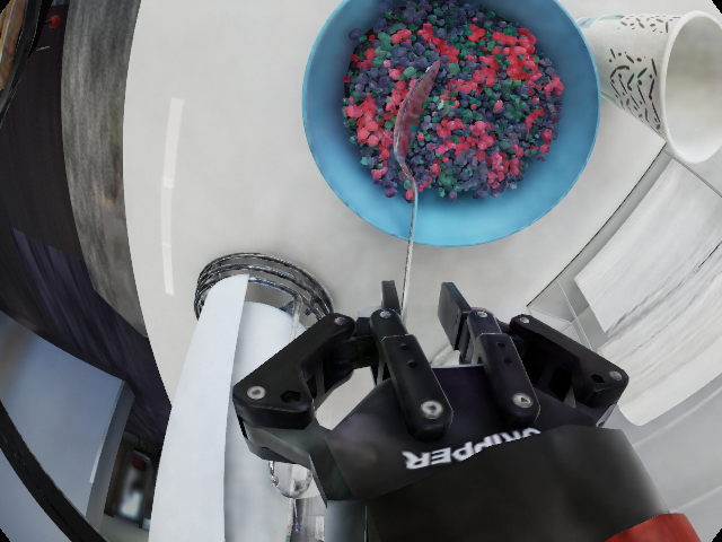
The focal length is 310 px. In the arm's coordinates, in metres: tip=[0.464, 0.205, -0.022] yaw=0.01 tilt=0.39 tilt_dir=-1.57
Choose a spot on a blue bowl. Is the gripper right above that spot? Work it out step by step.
Blue bowl: pixel (547, 176)
Going straight down, the gripper lands at: (409, 257)
Offset right in the image ≈ 0.096 m
Offset up in the image ≈ 0.055 m
Image right, in the arm's axes = (cos(yaw), sin(yaw)) = (cos(0.01), sin(0.01)) = (1.000, 0.010)
Image up, in the arm's axes = (-sin(yaw), cos(yaw)) = (-0.010, 1.000)
Move = offset right * image right + offset up * image up = 0.096 * (1.000, 0.010) + 0.055 * (-0.010, 1.000) = (0.095, 0.056) m
Goal = tip + move = (0.464, 0.205) + (0.095, 0.056) = (0.559, 0.261) m
Distance to move = sqrt(0.095^2 + 0.056^2) = 0.110 m
Lined up (within 0.02 m)? 0.110 >= 0.02, so no
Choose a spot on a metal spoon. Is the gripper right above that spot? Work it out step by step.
Metal spoon: pixel (406, 114)
Going straight down, the gripper lands at: (409, 257)
Offset right in the image ≈ -0.006 m
Offset up in the image ≈ 0.081 m
Image right, in the arm's axes = (cos(yaw), sin(yaw)) = (cos(0.01), sin(0.01)) = (1.000, 0.010)
Image up, in the arm's axes = (-sin(yaw), cos(yaw)) = (-0.010, 1.000)
Move = offset right * image right + offset up * image up = -0.006 * (1.000, 0.010) + 0.081 * (-0.010, 1.000) = (-0.007, 0.081) m
Goal = tip + move = (0.464, 0.205) + (-0.007, 0.081) = (0.457, 0.286) m
Distance to move = sqrt((-0.007)^2 + 0.081^2) = 0.081 m
Lined up (within 0.02 m)? 0.081 >= 0.02, so no
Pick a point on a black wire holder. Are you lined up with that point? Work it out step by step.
Black wire holder: pixel (292, 303)
Going straight down, the gripper lands at: (409, 257)
Offset right in the image ≈ -0.095 m
Offset up in the image ≈ -0.093 m
Image right, in the arm's axes = (cos(yaw), sin(yaw)) = (cos(0.01), sin(0.01)) = (1.000, 0.010)
Image up, in the arm's axes = (-sin(yaw), cos(yaw)) = (-0.010, 1.000)
Move = offset right * image right + offset up * image up = -0.095 * (1.000, 0.010) + (-0.093) * (-0.010, 1.000) = (-0.094, -0.094) m
Goal = tip + move = (0.464, 0.205) + (-0.094, -0.094) = (0.370, 0.111) m
Distance to move = sqrt((-0.094)^2 + (-0.094)^2) = 0.133 m
Lined up (within 0.02 m)? 0.133 >= 0.02, so no
